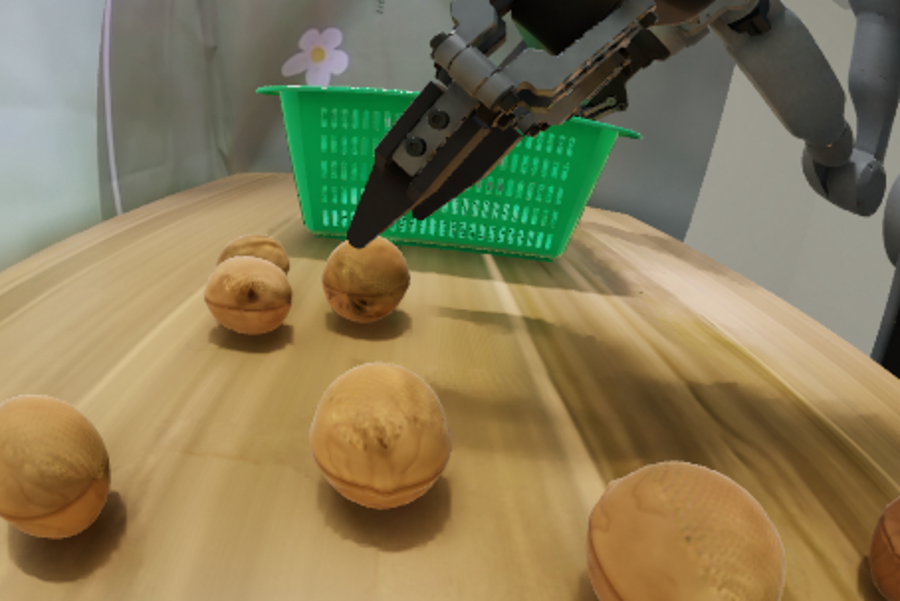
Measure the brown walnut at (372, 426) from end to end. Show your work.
Physical size ~ 3.1 cm
Edge pixels: (330, 384), (431, 485)
Apparent size = sqrt((431 - 330)**2 + (485 - 384)**2) = 143 px
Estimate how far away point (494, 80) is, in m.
0.10
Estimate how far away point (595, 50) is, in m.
0.09
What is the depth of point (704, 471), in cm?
7.2
